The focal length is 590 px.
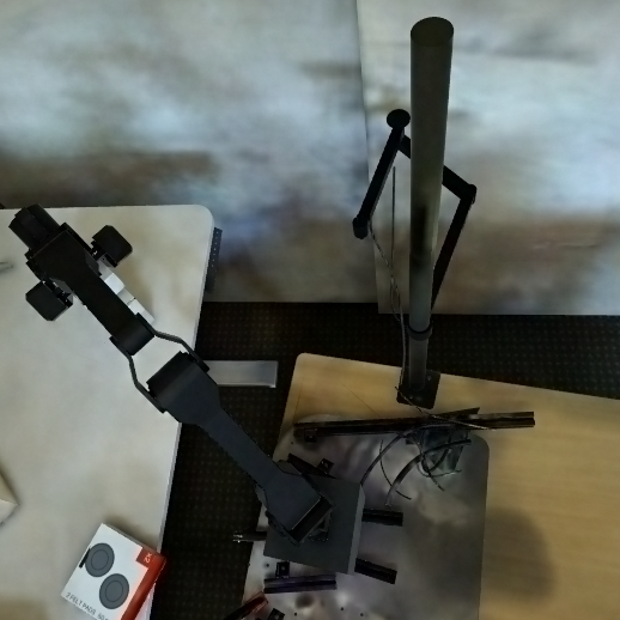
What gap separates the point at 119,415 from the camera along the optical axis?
1.104 meters

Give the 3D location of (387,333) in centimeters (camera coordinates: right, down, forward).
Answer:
(27.3, 8.2, 209.3)

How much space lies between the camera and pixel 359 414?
123.8 cm

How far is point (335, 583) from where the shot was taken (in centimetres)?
108.8

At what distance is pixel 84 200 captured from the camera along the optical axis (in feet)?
5.399

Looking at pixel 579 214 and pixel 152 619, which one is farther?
pixel 152 619

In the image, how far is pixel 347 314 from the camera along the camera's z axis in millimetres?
2144

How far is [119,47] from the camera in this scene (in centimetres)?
113.4

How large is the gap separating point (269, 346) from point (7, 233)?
3.355 feet

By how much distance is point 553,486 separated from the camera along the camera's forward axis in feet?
3.710

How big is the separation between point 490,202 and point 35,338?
1.097 meters

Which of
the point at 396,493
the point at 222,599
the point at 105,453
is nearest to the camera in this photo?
the point at 105,453

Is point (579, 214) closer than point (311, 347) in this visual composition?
Yes

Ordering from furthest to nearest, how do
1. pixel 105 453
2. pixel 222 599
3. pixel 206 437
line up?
pixel 206 437 > pixel 222 599 > pixel 105 453

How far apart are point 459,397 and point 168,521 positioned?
115.5cm

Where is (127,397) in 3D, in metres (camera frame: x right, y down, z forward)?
(-0.348, 0.167, 1.117)

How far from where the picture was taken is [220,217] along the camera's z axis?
168.1cm

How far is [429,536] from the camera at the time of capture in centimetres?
111.4

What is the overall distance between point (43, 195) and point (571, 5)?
1.377 m

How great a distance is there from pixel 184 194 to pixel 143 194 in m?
0.120

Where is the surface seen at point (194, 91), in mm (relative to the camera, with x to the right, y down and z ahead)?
(-247, -467, 1233)

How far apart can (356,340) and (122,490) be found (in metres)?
1.182
